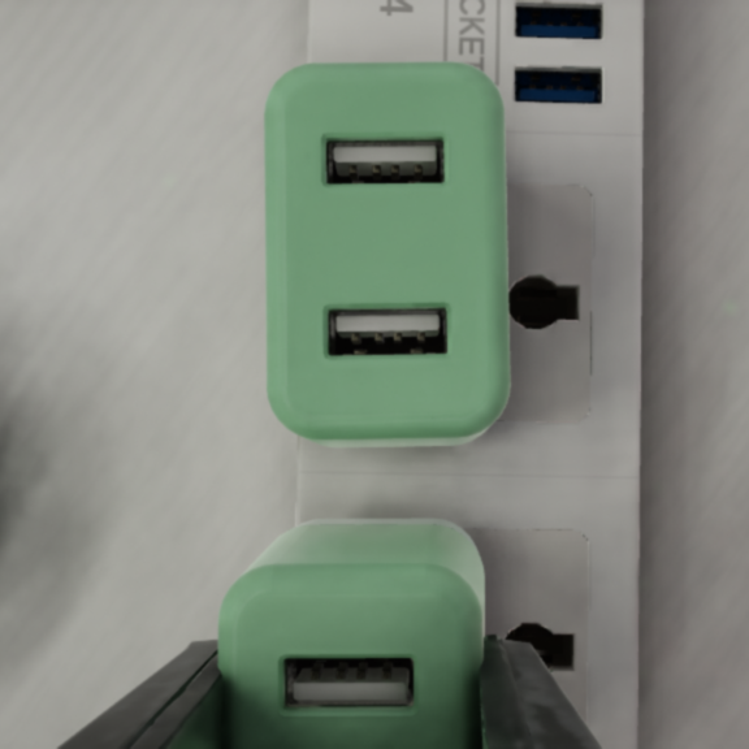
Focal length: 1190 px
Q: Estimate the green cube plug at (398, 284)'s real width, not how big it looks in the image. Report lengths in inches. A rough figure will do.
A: Around 1 inch, I'd say.
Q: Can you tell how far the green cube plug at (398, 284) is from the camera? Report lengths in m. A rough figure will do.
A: Looks like 0.12 meters.
